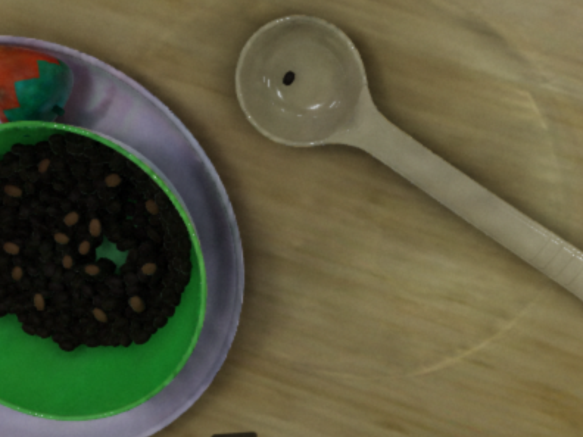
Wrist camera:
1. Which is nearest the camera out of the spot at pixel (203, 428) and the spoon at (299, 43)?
the spoon at (299, 43)
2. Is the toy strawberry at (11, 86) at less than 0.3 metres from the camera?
no
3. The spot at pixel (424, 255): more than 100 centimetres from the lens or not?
no
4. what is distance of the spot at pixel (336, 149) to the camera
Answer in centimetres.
approx. 51.3 centimetres
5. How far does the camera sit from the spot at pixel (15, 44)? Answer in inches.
approx. 19.7 inches
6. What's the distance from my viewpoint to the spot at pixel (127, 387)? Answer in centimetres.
approx. 51.4 centimetres
